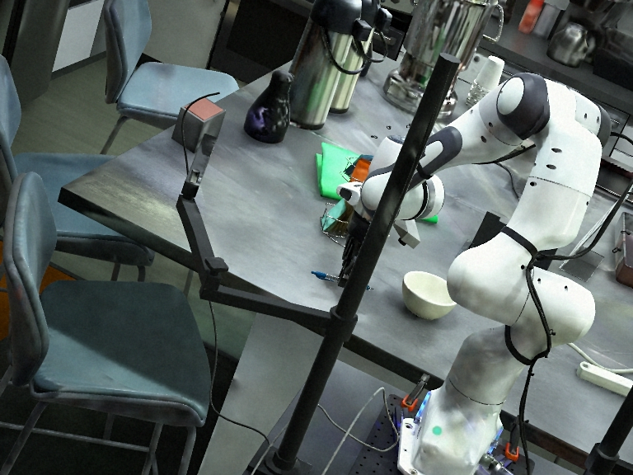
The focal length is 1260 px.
**What distance is the seat at (140, 378) from the camera at?
A. 288 cm
B. 139 cm**
A

**distance from camera to the steel airpot at (328, 44)?
A. 70 cm
B. 153 cm
C. 336 cm**
C

**Tell me how far into the scene the white bowl at (424, 291) sits, measured from the camera.
A. 140 cm
B. 199 cm
C. 283 cm
D. 98 cm**
C

